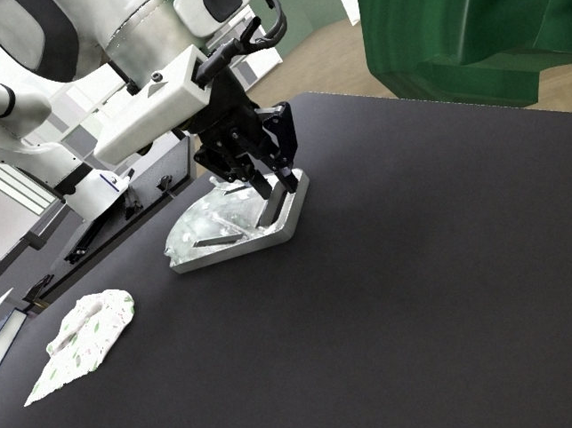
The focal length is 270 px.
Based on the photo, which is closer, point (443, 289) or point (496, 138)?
point (443, 289)

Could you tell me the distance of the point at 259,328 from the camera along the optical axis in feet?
0.89

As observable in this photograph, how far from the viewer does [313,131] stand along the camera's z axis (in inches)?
19.13

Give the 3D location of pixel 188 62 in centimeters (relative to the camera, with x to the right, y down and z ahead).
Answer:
(-6.2, -9.3, 15.3)

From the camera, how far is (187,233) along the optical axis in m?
0.45

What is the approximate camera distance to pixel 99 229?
824 mm

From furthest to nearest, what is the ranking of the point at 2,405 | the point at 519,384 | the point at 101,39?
1. the point at 2,405
2. the point at 101,39
3. the point at 519,384

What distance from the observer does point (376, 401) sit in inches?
7.42

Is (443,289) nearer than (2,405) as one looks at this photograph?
Yes

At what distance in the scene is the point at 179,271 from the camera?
16.08 inches

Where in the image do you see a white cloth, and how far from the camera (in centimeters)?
[87, 327], 43.6 centimeters

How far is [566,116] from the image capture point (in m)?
0.25

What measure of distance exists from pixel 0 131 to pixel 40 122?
93 millimetres

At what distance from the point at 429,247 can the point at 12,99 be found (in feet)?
2.97

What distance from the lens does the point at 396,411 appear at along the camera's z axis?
0.593ft

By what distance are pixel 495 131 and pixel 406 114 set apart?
11.3cm

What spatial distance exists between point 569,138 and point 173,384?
0.41 m

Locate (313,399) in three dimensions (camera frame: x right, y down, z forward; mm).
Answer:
(15, 130, 207)
